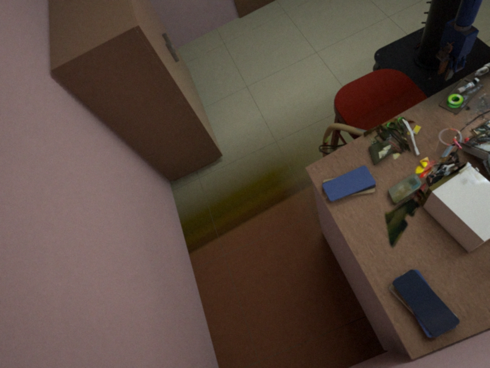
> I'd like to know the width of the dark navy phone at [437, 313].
7.9 centimetres
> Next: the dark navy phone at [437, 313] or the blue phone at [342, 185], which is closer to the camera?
The dark navy phone
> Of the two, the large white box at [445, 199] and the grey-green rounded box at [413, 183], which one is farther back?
The grey-green rounded box
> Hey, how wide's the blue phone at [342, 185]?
7.9 centimetres
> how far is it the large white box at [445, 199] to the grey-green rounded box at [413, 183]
15.1 centimetres
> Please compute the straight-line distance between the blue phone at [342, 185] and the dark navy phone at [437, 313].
46.0 centimetres
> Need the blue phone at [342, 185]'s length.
16.7 centimetres
